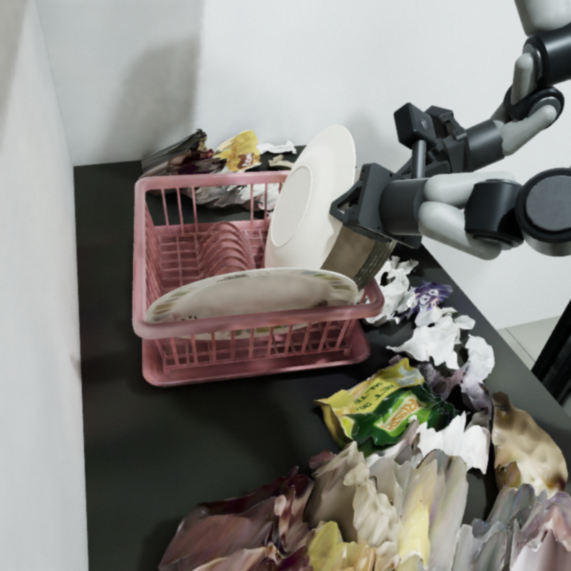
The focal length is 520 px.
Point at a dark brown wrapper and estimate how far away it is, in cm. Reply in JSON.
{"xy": [213, 535], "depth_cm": 49.4}
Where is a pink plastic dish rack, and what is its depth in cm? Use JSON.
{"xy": [154, 183], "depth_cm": 85.3}
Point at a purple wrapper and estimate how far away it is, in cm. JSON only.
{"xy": [410, 304], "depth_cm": 75.4}
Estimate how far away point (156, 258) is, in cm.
81.2
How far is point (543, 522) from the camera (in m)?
0.475
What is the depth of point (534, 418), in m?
0.680
